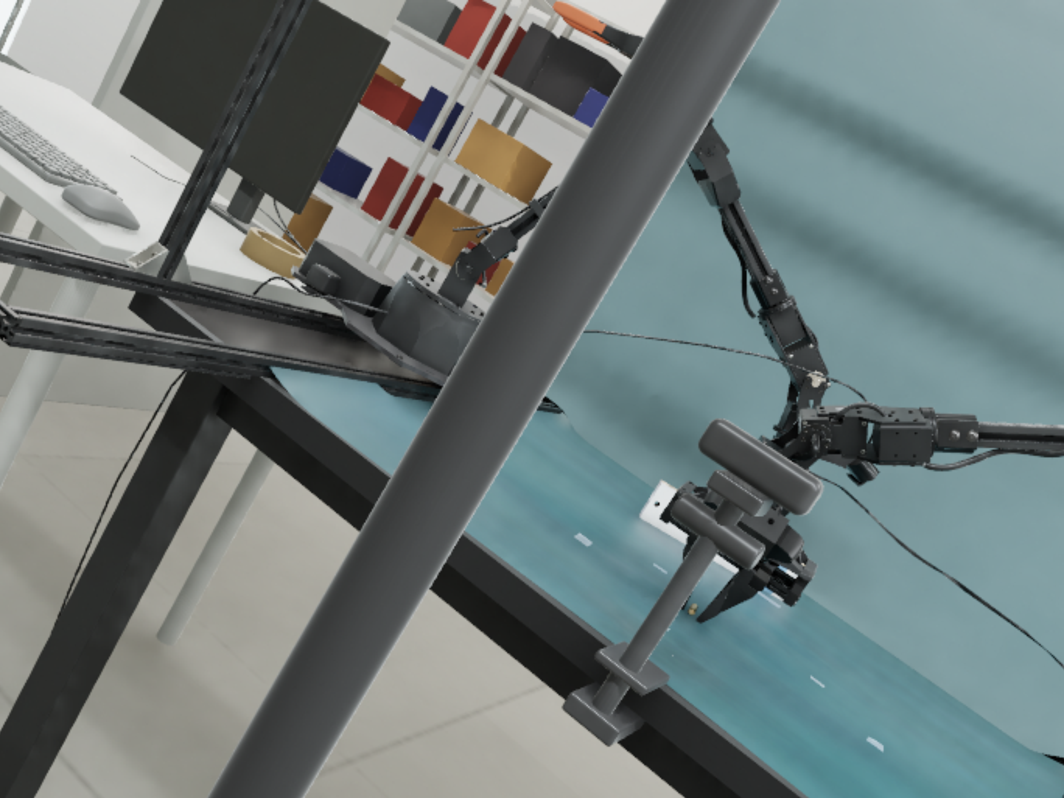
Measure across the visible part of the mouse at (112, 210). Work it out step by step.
Actual span ≈ 9.7 cm
Endpoints: (65, 187), (139, 224)
Span in pixels = √((139 − 65)² + (224 − 187)²) = 83 px
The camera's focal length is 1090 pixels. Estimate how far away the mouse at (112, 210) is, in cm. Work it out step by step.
Distance = focal length × actual span / span in pixels = 1090 × 9.7 / 83 = 127.4 cm
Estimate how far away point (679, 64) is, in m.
0.404
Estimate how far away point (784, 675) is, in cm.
107.3
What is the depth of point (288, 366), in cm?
105.0
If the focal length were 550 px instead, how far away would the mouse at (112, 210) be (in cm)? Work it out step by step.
Distance = focal length × actual span / span in pixels = 550 × 9.7 / 83 = 64.3 cm
